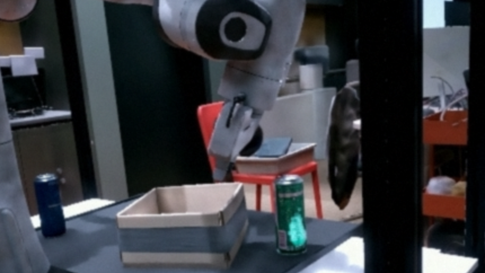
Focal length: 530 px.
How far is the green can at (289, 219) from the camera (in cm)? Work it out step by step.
Physical size: about 14.1 cm
Endpoints: (287, 174), (291, 256)
Size in the image = sqrt((291 - 287)^2 + (256 - 174)^2) = 82 px
Distance = focal length * physical size / size in the image = 530 * 14.1 / 82 = 91.1 cm
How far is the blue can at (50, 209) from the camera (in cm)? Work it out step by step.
Physical size: about 13.9 cm
Endpoints: (44, 175), (55, 237)
Size in the image = sqrt((55 - 44)^2 + (237 - 175)^2) = 63 px
Distance = focal length * physical size / size in the image = 530 * 13.9 / 63 = 116.9 cm
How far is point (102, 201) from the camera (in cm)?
147.1
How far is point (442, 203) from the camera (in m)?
1.989
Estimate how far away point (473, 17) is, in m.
0.786
